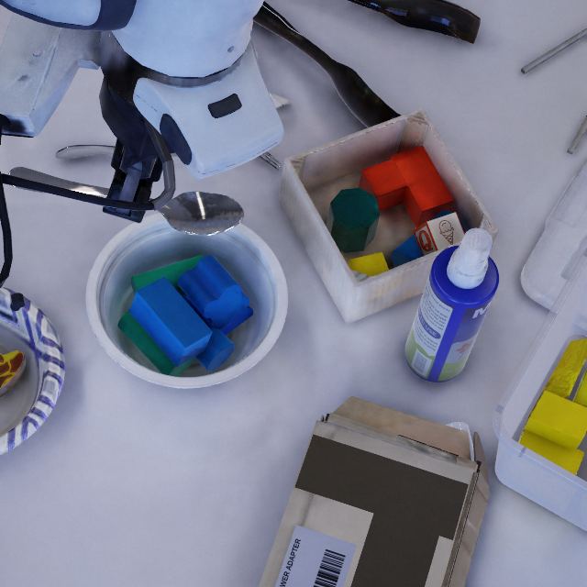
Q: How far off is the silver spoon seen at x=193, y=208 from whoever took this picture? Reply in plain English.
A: Judging by eye, the silver spoon seen at x=193, y=208 is 1.070 m from the camera.
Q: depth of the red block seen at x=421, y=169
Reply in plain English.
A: Judging by eye, the red block seen at x=421, y=169 is 1.217 m from the camera.
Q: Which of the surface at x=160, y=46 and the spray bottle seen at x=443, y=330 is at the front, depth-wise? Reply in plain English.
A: Out of the surface at x=160, y=46 and the spray bottle seen at x=443, y=330, closest to the camera is the surface at x=160, y=46.
